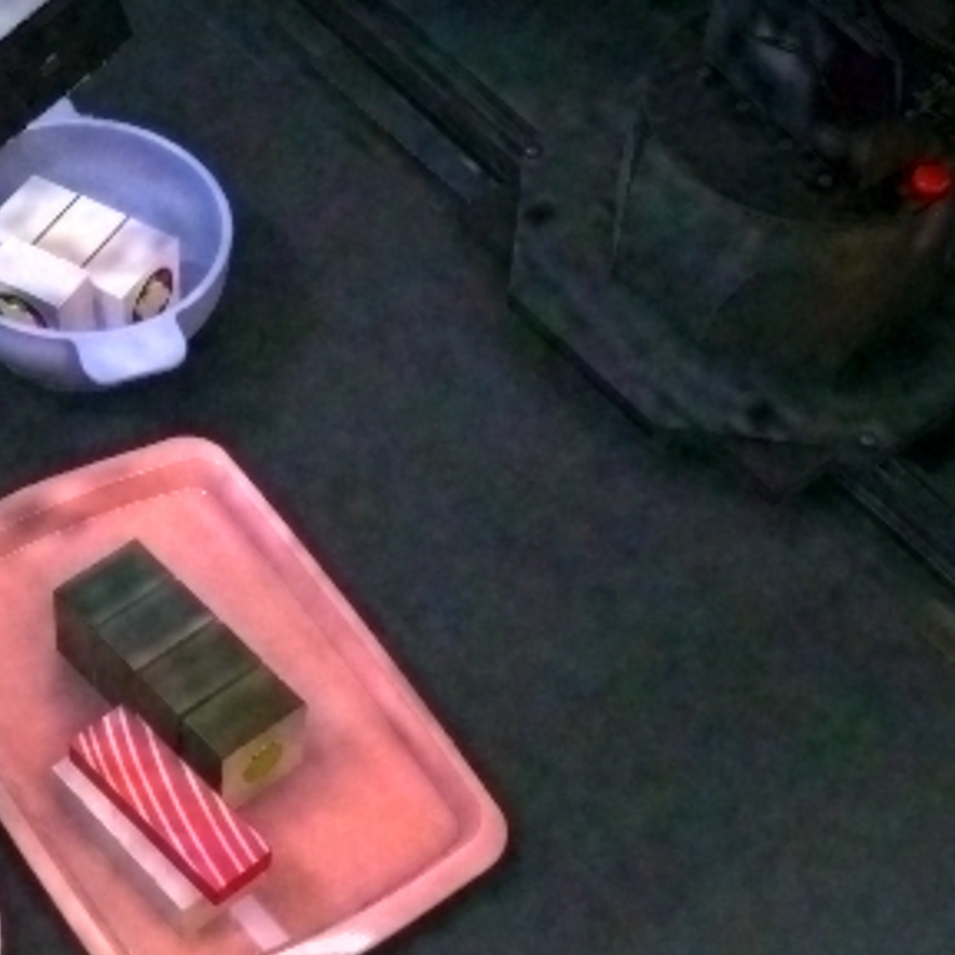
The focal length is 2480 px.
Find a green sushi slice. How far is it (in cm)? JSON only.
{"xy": [167, 621], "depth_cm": 86.4}
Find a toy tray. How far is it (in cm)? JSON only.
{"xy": [399, 784], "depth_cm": 87.2}
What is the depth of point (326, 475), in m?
0.95
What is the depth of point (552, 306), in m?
0.97
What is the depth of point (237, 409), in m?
0.97
